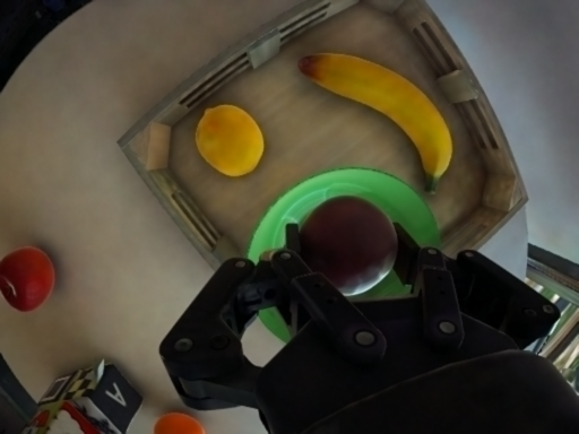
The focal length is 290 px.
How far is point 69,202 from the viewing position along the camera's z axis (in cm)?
26.9

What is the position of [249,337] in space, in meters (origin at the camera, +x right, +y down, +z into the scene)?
(-0.046, 0.139, 0.314)

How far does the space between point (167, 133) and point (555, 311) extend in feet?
0.986

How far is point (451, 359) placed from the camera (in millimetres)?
66

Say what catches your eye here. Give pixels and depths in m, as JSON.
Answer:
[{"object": "yellow lemon", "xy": [225, 129], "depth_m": 0.206}, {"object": "yellow banana", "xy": [368, 89], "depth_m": 0.224}, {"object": "red apple", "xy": [36, 276], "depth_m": 0.234}]

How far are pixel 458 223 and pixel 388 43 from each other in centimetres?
21.1

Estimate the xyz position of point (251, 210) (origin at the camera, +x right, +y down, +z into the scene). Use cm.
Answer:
(-3.6, -0.6, 27.7)

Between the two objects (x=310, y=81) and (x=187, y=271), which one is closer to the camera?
(x=310, y=81)

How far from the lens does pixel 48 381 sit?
1.067ft

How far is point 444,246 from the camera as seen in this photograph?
0.288 m

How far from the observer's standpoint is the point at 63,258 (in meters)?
0.282

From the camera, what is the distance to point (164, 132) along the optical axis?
24.1 centimetres

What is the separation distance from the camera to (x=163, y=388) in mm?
328

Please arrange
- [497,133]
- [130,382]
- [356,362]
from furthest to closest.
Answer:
[130,382] > [497,133] > [356,362]

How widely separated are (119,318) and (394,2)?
18.39 inches

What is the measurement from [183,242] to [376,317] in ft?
0.792

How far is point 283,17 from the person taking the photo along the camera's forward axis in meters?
0.196

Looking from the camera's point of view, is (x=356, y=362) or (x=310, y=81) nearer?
(x=356, y=362)
